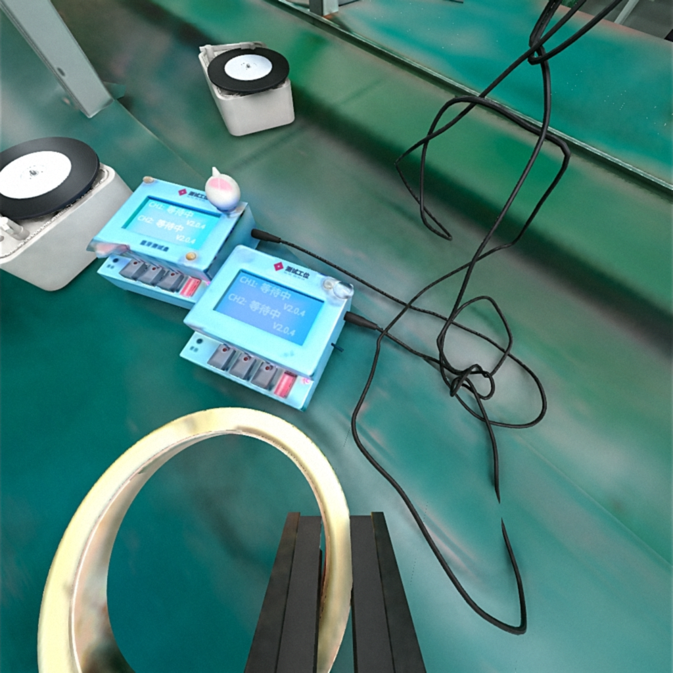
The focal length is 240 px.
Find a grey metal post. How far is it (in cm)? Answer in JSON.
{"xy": [67, 69], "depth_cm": 28.9}
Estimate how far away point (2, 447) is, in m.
0.184
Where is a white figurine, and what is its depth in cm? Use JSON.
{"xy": [225, 200], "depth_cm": 18.7}
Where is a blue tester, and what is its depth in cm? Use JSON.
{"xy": [283, 327], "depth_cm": 17.4}
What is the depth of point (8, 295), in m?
0.230
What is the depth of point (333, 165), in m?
0.325
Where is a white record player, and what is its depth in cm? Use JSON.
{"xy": [256, 98], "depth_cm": 31.2}
